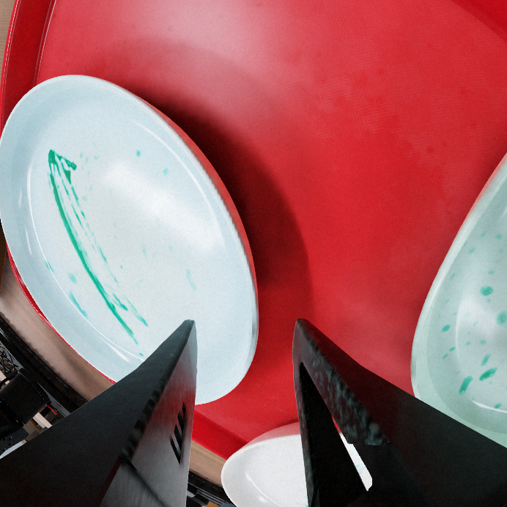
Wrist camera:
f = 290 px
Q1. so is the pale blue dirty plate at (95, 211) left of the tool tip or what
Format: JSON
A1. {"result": true}

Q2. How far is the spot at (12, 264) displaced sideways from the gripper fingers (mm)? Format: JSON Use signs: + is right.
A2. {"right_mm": -188}

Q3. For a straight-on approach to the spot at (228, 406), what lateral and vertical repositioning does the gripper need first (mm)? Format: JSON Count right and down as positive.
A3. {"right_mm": -8, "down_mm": 107}

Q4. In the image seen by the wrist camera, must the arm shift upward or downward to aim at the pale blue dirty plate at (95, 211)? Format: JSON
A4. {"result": "up"}

